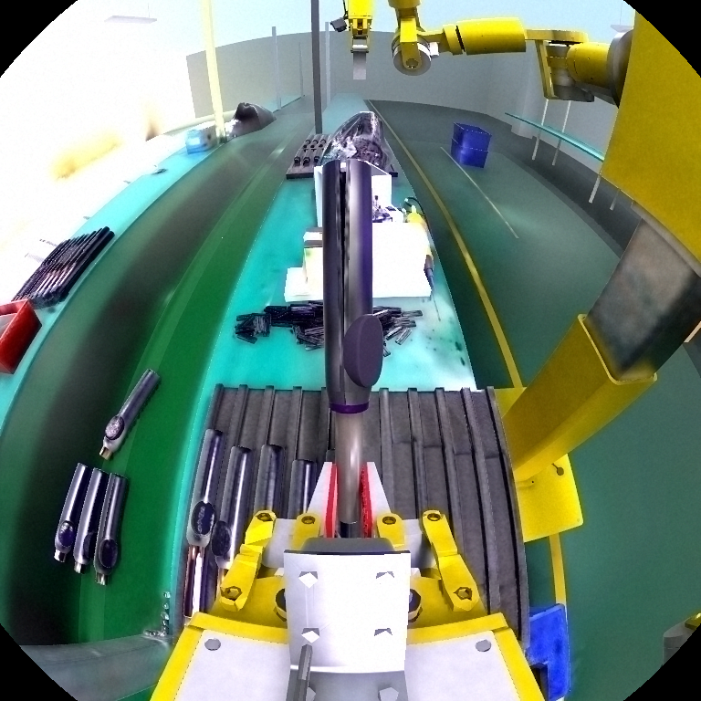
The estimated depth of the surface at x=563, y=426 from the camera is 43.7 centimeters.
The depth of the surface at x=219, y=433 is 32.1 centimeters.
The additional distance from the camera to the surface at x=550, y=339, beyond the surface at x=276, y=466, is 114.1 centimeters.
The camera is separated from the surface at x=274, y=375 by 41.3 centimeters.
